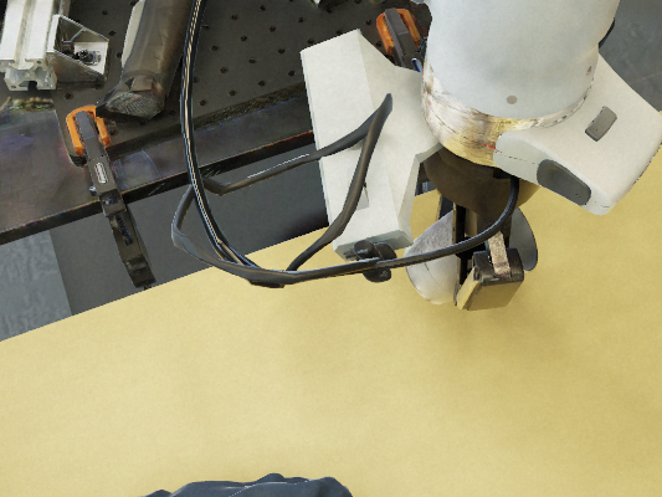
(1) What distance separates pixel (319, 70) from the camera? Round it.
Solution: 66 cm, roughly.
(2) If I drew a straight line from pixel (65, 148) to pixel (517, 235), how long would it be? Round it.
Solution: About 38 cm apart.
(3) Quick one: pixel (65, 148) or pixel (530, 109), which is farther out from the camera?
Solution: Pixel (65, 148) is the more distant one.
(4) i need the depth for pixel (517, 235)
Round it.
Solution: Depth: 80 cm.
(5) please estimate depth for pixel (530, 251)
Round it.
Solution: Maybe 79 cm.
(6) depth of pixel (265, 145)
Round it.
Solution: The depth is 94 cm.
(7) Pixel (530, 251) and pixel (319, 70): distance? Round it.
Solution: 22 cm
